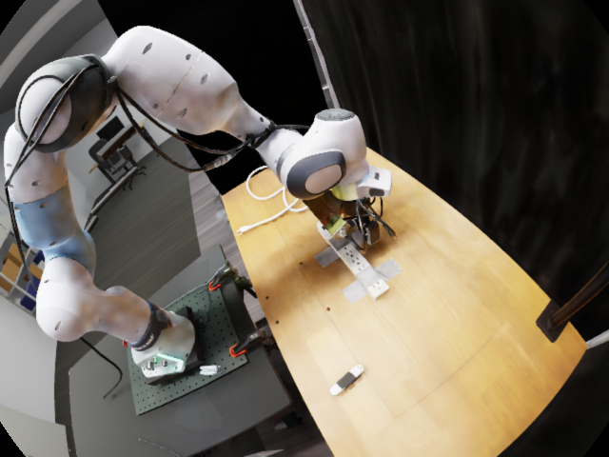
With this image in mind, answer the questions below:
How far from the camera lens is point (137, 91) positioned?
21.2 cm

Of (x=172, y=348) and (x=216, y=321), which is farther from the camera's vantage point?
(x=216, y=321)

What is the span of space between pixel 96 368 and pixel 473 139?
4.749ft

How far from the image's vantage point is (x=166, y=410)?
480mm

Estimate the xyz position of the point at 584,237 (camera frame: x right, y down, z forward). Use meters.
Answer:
(0.550, 0.018, 0.261)

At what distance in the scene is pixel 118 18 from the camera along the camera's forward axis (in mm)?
428

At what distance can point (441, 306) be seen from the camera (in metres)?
0.479

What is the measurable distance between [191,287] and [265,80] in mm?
790

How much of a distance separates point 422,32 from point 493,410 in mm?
814

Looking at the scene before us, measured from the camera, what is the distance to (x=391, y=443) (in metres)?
0.335

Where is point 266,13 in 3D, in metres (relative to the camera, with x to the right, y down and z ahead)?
(-0.135, -0.769, 0.650)

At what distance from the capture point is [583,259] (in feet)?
0.895

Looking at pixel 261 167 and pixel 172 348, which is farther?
pixel 261 167

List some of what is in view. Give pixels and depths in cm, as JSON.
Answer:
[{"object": "white power strip", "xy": [353, 258], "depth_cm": 60.3}]

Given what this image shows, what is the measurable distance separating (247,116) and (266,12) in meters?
0.628

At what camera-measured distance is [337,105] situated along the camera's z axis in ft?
3.465

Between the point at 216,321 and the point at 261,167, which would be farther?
the point at 261,167

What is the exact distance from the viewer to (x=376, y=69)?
62.5 cm
